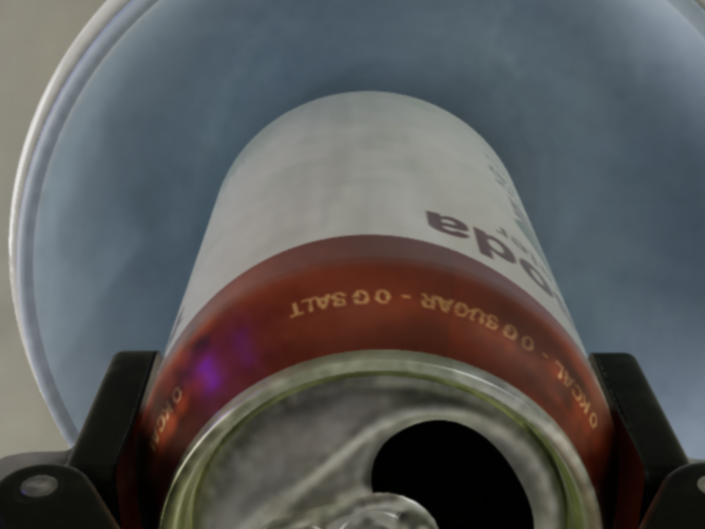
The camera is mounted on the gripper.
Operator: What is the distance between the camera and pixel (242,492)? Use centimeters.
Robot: 14.5 cm
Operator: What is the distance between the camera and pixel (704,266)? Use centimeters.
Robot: 25.8 cm
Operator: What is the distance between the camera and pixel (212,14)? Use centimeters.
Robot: 24.7 cm
